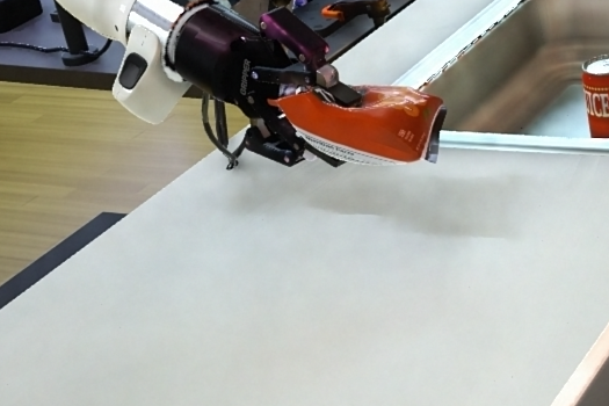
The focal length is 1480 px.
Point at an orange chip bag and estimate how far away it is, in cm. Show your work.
Pixel: (369, 138)
Opposite edges: (290, 122), (441, 127)
Size in pixels = √((441 - 290)² + (127 - 122)²) = 151 px
Actual size ≈ 13.3 cm
Depth = focal length · actual size / size in pixels = 1480 · 13.3 / 151 = 130.4 cm
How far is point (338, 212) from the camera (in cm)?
133.0
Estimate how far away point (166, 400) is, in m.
1.088
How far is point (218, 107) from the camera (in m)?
1.541
